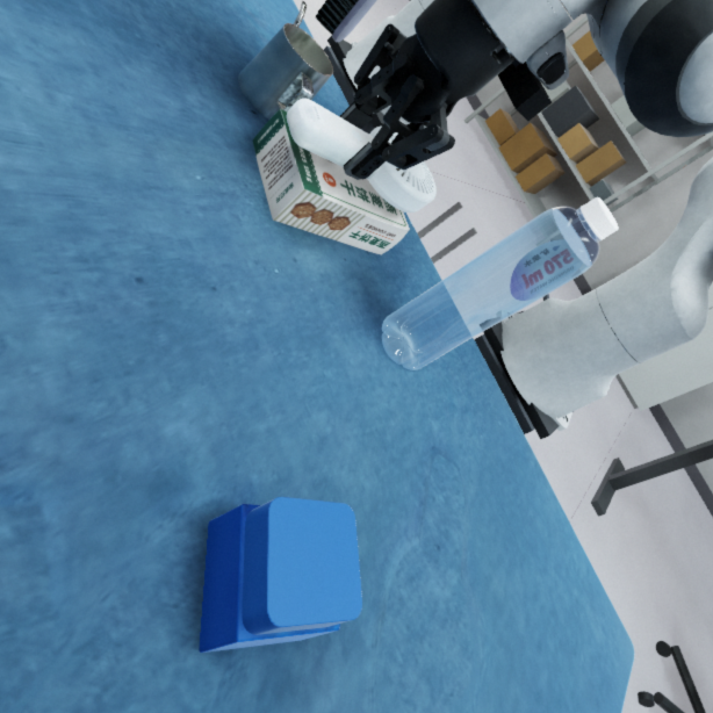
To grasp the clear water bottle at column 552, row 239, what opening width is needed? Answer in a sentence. It measures about 2.3 inches.
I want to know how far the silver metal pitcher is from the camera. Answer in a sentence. I'd estimate 19.8 inches.
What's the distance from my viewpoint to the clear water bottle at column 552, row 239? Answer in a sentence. I'd estimate 15.6 inches.
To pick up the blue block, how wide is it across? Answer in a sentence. I'd put it at 3.2 inches.
